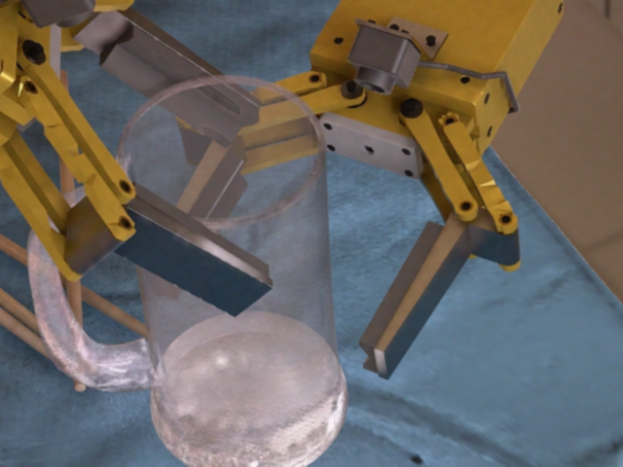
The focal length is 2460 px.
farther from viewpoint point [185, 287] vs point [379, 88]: point [379, 88]
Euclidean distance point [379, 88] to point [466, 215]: 7 centimeters
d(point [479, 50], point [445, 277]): 11 centimeters
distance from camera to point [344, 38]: 110 centimeters
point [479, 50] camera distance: 108 centimeters
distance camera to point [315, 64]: 110 centimeters
